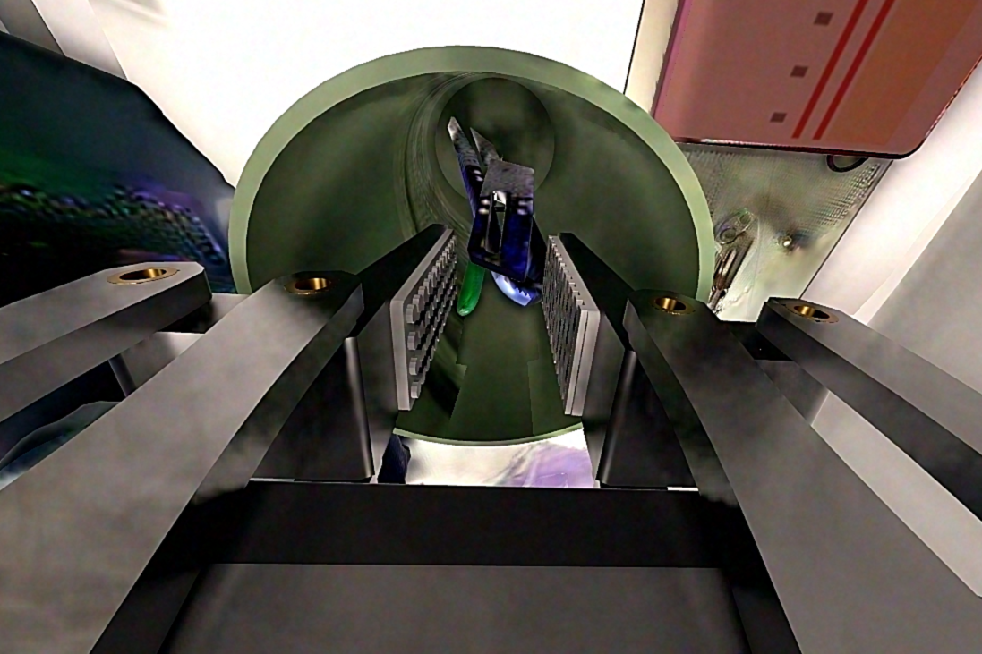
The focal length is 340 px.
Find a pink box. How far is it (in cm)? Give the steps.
Position in the image: (806, 80)
Edge pixels: (667, 47), (966, 81)
Size in the image = sqrt((966 - 667)^2 + (81 - 47)^2) = 301 px
True size ≈ 16.6 cm
Depth = focal length * true size / size in the image = 340 * 16.6 / 301 = 18.8 cm
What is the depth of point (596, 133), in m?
0.099
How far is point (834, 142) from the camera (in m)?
0.200
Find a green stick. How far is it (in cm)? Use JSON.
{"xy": [469, 279], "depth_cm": 13.1}
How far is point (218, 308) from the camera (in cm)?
4.5
